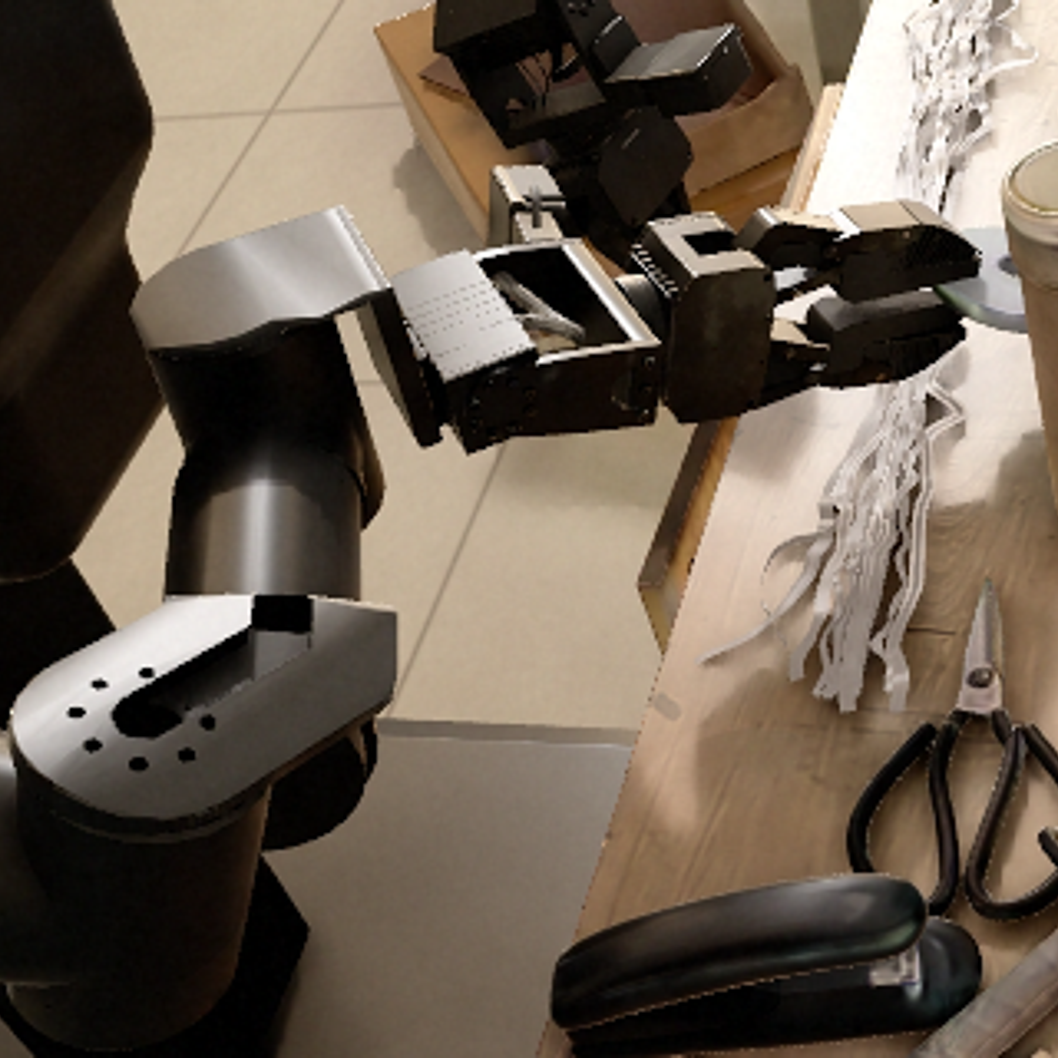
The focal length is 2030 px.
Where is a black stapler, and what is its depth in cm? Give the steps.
Location: (643, 1000)
Edge pixels: (549, 989), (978, 942)
Size in the image = √((978 − 549)² + (989 − 942)²) = 432 px
Actual size ≈ 17.1 cm
Depth = focal length × actual size / size in the image = 2030 × 17.1 / 432 = 80.4 cm
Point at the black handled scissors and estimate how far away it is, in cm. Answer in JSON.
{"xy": [973, 699], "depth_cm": 90.1}
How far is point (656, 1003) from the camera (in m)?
0.785
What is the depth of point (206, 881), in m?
0.626
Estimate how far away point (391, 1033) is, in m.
1.448
